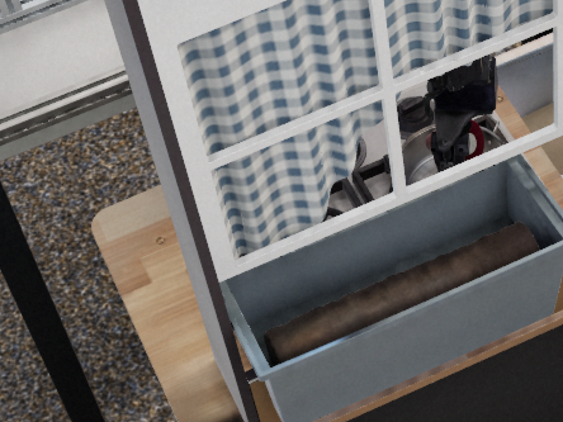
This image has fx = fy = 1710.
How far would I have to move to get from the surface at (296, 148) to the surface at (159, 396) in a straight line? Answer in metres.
~0.94 metres
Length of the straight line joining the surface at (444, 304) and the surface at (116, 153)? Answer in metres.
~1.07 metres
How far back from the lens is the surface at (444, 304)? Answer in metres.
~1.24 metres
